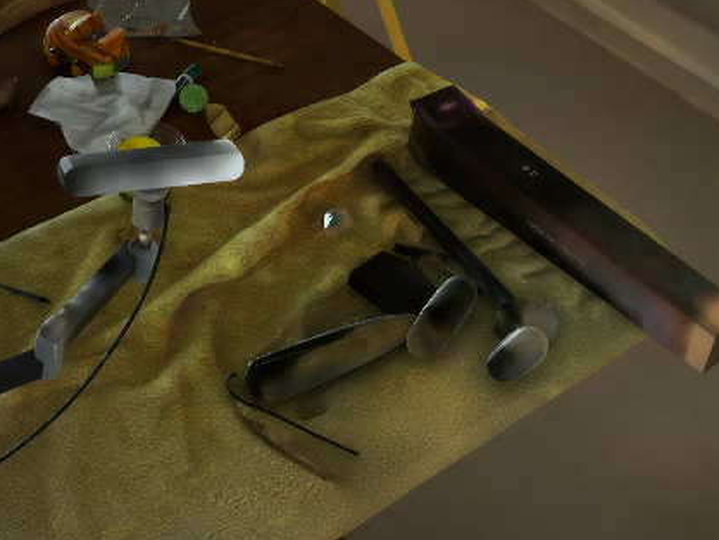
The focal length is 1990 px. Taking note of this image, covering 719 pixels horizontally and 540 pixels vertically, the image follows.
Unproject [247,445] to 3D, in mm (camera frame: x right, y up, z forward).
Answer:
(-129, -203, 2301)

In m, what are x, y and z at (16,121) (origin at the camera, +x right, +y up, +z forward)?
(-0.467, 0.202, 2.721)

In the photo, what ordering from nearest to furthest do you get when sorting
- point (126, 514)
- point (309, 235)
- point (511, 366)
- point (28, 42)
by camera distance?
point (126, 514) < point (511, 366) < point (309, 235) < point (28, 42)

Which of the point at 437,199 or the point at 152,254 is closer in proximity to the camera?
the point at 152,254

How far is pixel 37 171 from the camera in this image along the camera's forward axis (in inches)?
104.16

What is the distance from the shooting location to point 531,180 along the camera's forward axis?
2629mm

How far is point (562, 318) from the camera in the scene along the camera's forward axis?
253.0cm

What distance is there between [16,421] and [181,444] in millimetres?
190

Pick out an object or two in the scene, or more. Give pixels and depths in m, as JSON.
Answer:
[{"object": "long dark box", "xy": [521, 209], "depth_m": 2.617}, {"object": "orange toy", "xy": [69, 30], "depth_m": 2.795}, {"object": "clear plastic packaging", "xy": [152, 4], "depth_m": 2.926}]

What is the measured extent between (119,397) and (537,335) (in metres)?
0.503

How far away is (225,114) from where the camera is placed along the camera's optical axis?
274.6 cm

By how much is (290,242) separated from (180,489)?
0.463m

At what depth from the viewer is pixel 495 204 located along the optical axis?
265.0 centimetres

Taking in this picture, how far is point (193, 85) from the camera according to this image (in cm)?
276.6

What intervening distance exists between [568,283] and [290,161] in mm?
414

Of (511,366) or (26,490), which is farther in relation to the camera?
(511,366)

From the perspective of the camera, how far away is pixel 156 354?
2396mm

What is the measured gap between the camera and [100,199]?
2.604m
